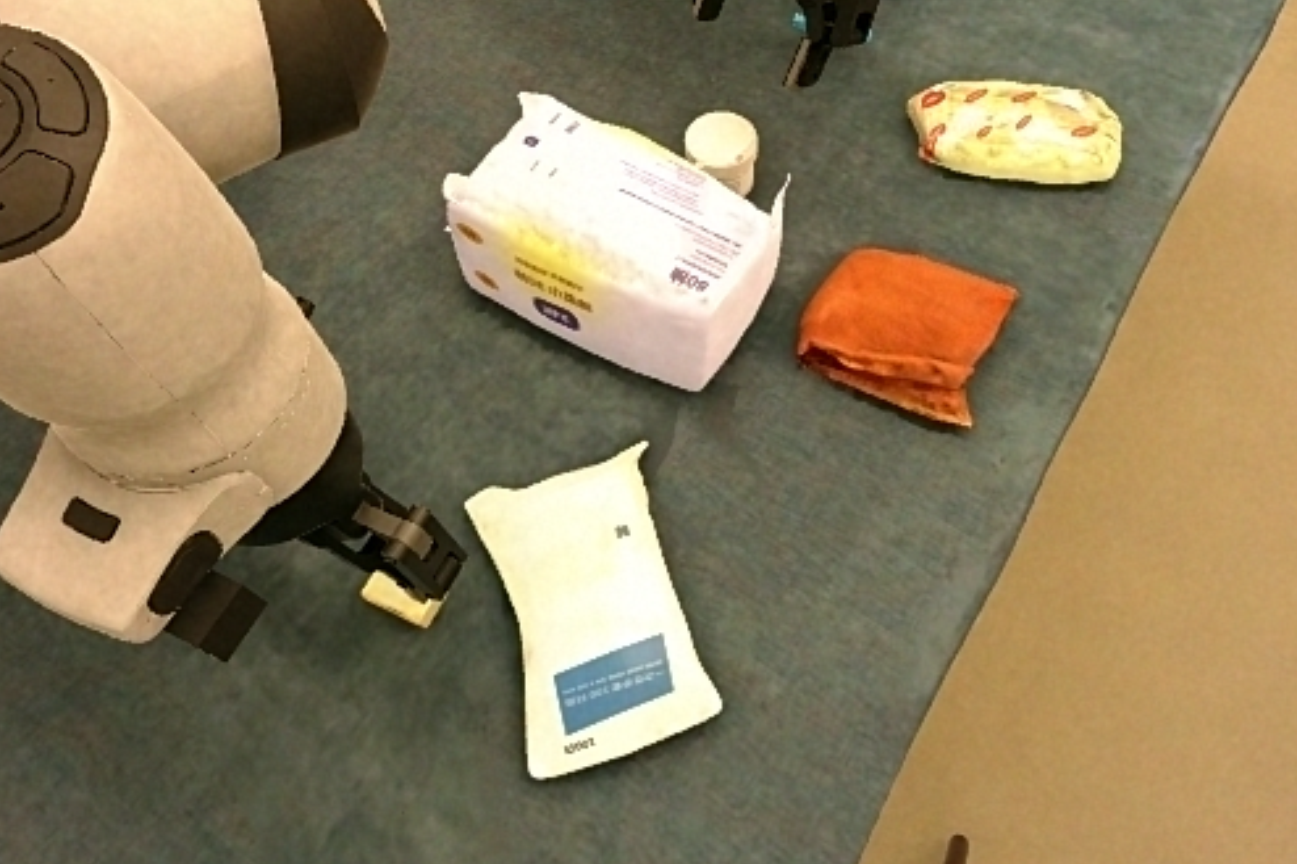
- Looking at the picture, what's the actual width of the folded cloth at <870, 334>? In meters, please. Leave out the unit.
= 0.12
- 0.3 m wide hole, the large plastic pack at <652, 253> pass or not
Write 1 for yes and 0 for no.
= 1
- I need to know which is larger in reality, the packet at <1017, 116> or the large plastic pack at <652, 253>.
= large plastic pack
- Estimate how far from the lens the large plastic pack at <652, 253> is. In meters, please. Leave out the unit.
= 0.62
